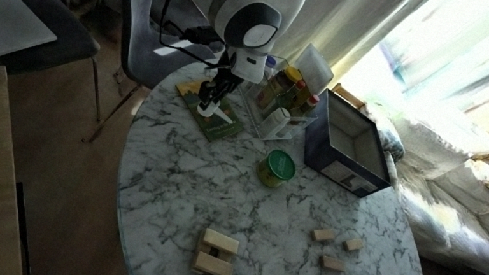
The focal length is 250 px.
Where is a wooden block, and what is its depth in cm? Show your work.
Location: (221, 243)
Edges: (202, 234), (237, 248)
Size in pixels = sqrt((237 - 202)^2 + (248 - 234)^2) = 38 px
True size ≈ 7.7 cm
Distance = focal length * true size / size in pixels = 250 * 7.7 / 38 = 50.7 cm
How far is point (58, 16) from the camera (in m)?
0.967
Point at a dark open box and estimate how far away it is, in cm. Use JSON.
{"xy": [362, 163], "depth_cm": 95.1}
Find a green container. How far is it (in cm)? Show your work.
Location: (280, 158)
Edges: (269, 153), (293, 176)
Size in pixels = sqrt((293 - 269)^2 + (176 - 153)^2) = 33 px
True size ≈ 8.7 cm
Distance = focal length * true size / size in pixels = 250 * 8.7 / 33 = 65.9 cm
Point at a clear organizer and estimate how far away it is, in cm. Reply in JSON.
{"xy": [267, 126], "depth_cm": 72.3}
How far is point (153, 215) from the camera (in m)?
0.476
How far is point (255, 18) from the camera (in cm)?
37.0
